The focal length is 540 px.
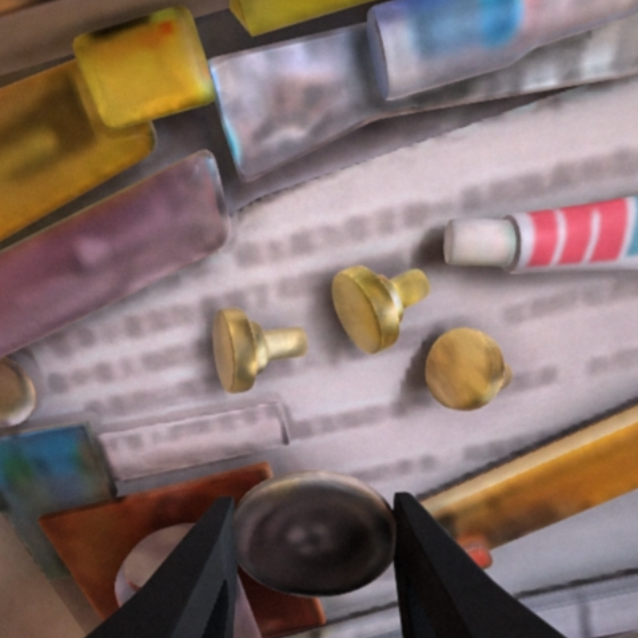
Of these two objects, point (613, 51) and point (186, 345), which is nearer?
point (613, 51)

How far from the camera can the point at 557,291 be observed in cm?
11.9

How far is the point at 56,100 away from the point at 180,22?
2.4cm

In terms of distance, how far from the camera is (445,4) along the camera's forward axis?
78 mm

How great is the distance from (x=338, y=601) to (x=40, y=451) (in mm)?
96

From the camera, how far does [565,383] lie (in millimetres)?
129

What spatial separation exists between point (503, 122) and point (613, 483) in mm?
88

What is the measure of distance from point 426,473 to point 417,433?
0.044 feet

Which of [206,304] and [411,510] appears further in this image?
[206,304]

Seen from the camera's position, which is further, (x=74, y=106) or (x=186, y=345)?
(x=186, y=345)

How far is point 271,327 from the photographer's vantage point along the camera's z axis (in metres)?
0.12

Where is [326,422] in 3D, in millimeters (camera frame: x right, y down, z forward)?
(2, 26, 132)

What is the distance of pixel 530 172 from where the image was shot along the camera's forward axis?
0.11 metres

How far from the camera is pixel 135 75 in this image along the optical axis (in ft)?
0.27

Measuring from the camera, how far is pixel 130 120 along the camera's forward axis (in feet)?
0.28

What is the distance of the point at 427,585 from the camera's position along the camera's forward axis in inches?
3.01

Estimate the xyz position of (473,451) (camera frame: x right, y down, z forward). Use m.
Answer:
(0.040, 0.034, 0.137)
